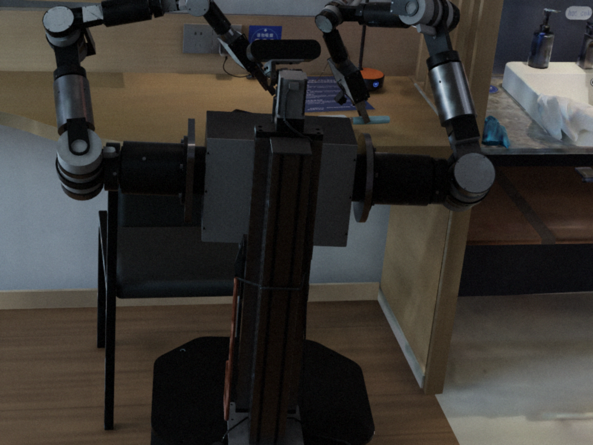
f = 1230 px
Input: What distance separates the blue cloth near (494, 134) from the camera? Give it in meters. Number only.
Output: 3.25
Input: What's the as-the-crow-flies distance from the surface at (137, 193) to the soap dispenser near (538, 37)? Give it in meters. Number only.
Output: 1.48
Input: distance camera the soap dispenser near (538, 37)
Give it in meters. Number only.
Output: 3.64
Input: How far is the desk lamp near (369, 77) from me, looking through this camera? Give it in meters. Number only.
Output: 3.55
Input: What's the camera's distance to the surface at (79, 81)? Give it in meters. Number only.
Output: 2.87
